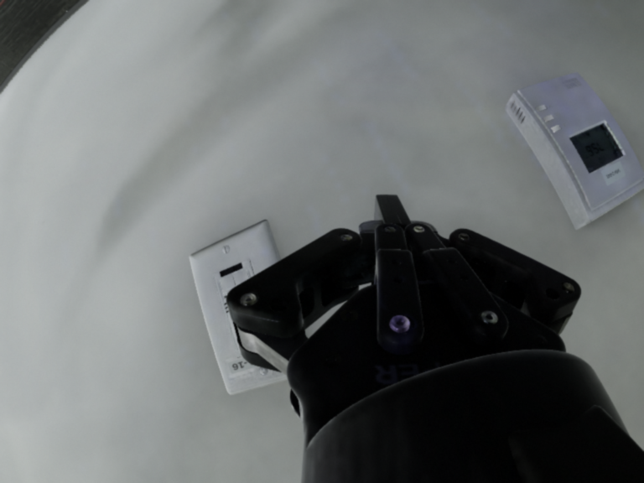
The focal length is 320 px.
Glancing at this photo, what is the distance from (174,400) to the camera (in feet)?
0.762

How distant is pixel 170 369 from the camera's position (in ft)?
0.787

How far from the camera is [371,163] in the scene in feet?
0.792

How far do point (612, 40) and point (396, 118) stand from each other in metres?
0.304

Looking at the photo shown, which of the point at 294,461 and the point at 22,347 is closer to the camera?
the point at 294,461

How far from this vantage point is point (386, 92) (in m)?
0.254

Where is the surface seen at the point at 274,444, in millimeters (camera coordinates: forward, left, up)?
(206, 35, -151)

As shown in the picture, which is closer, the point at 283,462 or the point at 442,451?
the point at 442,451

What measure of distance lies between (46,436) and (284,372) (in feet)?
1.470

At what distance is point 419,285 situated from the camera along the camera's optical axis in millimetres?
102

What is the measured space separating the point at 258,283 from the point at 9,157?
0.757 metres

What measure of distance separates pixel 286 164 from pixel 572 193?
22.4cm

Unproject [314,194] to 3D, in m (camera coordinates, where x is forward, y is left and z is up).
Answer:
(0.246, 0.006, 0.036)

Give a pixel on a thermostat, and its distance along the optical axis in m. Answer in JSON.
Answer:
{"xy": [587, 137], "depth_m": 0.183}

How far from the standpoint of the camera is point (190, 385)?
0.232 meters

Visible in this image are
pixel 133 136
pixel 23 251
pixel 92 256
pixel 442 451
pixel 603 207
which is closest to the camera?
pixel 442 451

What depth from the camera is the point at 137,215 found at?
0.287 meters

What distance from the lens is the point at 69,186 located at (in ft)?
1.106
